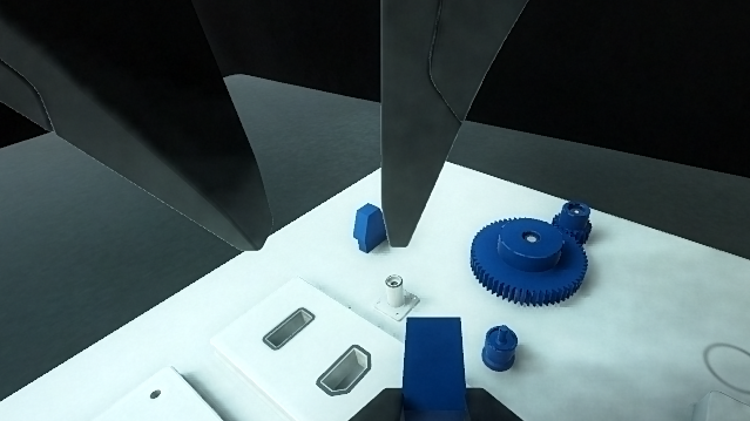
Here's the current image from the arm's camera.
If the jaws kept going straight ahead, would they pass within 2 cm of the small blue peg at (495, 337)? No
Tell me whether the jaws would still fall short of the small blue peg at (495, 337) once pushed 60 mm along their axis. Yes
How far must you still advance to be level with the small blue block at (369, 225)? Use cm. About 13.5 cm.
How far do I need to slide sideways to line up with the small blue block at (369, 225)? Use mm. 33 mm to the left, roughly.
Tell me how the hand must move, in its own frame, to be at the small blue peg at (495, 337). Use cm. You'd move 2.9 cm to the right, 1.7 cm down and 7.8 cm forward.
